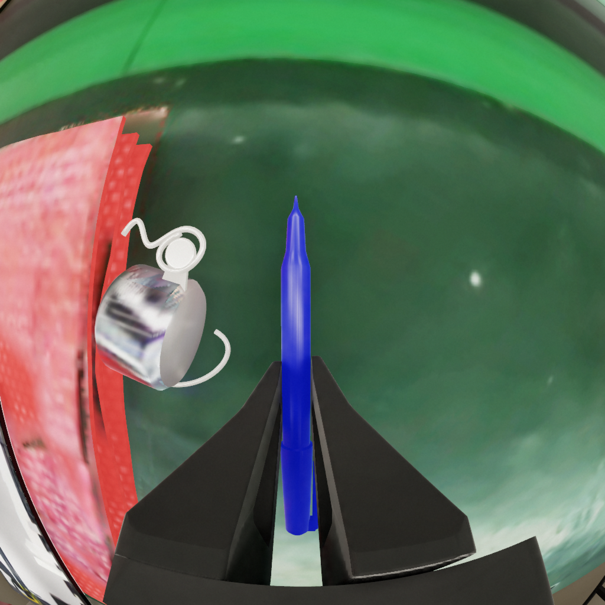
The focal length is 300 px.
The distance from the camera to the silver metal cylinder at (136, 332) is 0.08 metres.
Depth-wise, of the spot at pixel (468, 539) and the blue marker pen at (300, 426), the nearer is the spot at pixel (468, 539).
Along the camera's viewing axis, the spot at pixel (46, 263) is 0.09 metres out.
